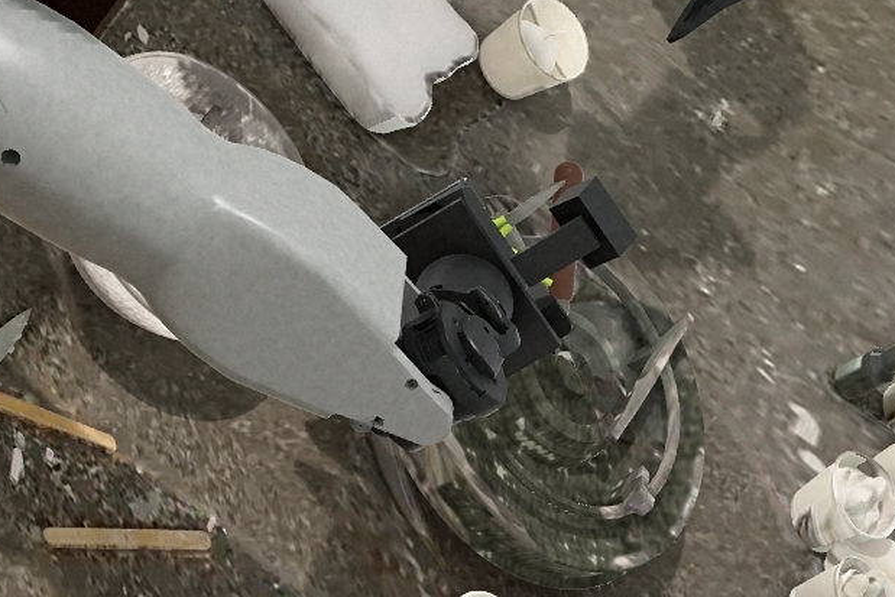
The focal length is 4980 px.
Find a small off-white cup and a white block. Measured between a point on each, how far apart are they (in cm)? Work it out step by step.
Small off-white cup: pixel (514, 64), depth ≈ 315.6 cm
White block: pixel (388, 71), depth ≈ 307.4 cm
Gap across the image ≈ 7.6 cm
Depth gap = 315.6 - 307.4 = 8.2 cm
Distance = sqrt(gap across the image^2 + depth gap^2) = sqrt(7.6^2 + 8.2^2) = 11.2 cm
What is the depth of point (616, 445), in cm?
306.6
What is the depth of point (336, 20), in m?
3.059
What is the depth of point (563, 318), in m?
2.829
